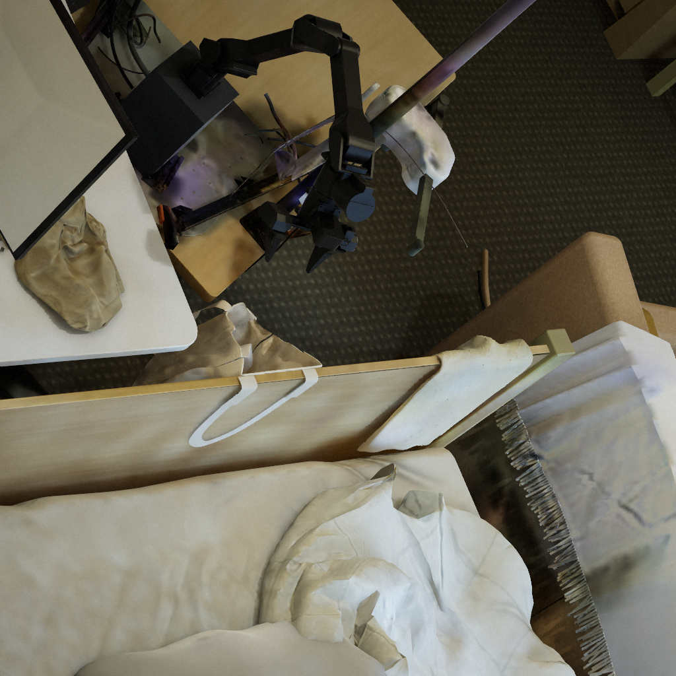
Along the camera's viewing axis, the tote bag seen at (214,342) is 4.42 metres out.
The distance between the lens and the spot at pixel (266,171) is 5.00 metres.
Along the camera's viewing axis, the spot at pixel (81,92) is 3.67 metres out.
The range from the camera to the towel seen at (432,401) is 4.78 metres.
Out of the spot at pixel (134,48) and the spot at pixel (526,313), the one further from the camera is the spot at pixel (526,313).
